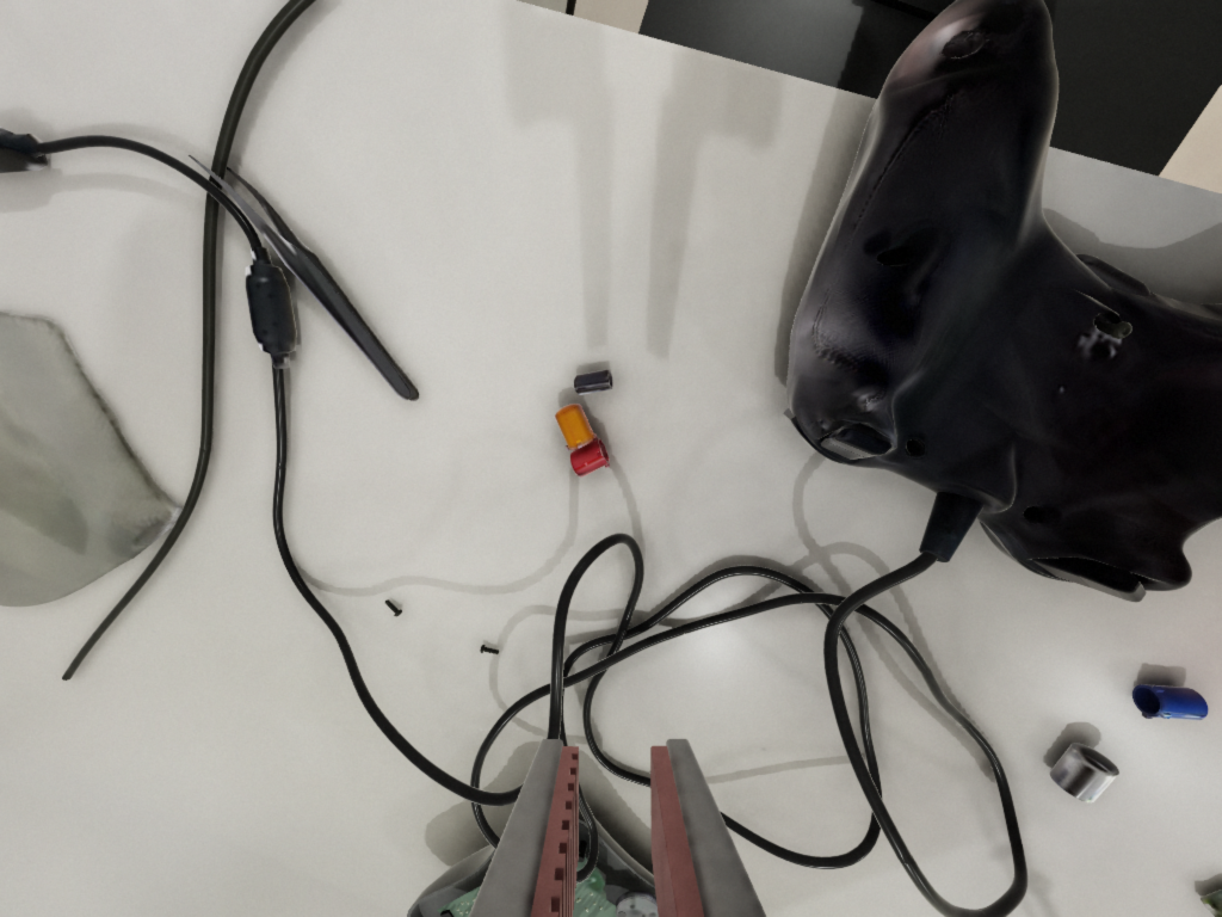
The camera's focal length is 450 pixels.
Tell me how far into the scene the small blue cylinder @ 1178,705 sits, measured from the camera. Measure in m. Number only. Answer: 0.156
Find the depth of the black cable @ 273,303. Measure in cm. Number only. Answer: 16.8
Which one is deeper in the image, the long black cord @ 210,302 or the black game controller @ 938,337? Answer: long black cord
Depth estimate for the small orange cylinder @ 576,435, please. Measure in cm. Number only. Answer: 16.4
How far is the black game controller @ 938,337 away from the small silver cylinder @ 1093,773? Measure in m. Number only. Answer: 0.185
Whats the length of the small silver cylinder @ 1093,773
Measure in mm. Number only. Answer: 20
